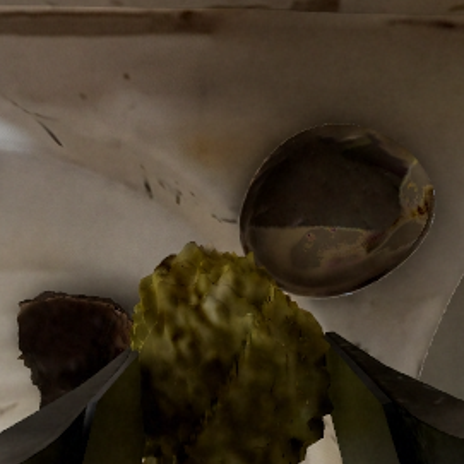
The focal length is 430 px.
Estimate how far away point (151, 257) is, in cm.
28.0
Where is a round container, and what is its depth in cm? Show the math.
Position in the image: (333, 218)
Edge pixels: (273, 150), (393, 270)
Span in pixels = sqrt((393 - 273)**2 + (270 - 150)**2) = 170 px
Real span ~ 8.3 cm
Distance from the camera = focal length * real span / span in pixels = 430 * 8.3 / 170 = 21.0 cm
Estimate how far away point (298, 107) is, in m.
0.227
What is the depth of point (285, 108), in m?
0.227
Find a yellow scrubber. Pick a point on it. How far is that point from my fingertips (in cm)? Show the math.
Where the fingertips would meet: at (233, 335), depth ~ 13.9 cm
Yellow scrubber: at (230, 322), depth ~ 12.7 cm
Forward = object depth - fingertip depth = 12.7 - 13.9 = -1.2 cm
Right of the fingertips ~ -0.1 cm
Down from the fingertips ~ -0.6 cm
Straight-line distance = sqrt(forward**2 + right**2 + down**2) = sqrt((-1.2)**2 + (-0.1)**2 + (-0.6)**2) = 1.3 cm
